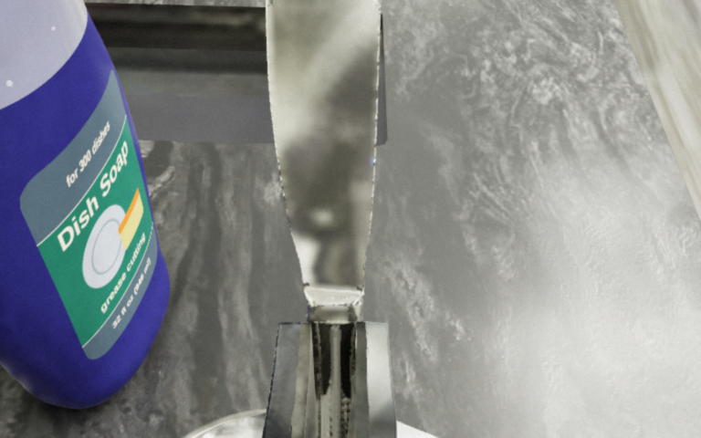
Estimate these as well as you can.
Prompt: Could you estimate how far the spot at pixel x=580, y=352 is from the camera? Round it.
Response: 0.37 m, roughly.

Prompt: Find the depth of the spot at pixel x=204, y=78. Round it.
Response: 0.75 m or so.

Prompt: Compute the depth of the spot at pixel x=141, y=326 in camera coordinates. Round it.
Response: I'd estimate 0.34 m.

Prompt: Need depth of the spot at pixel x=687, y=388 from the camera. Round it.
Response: It's about 0.36 m away.

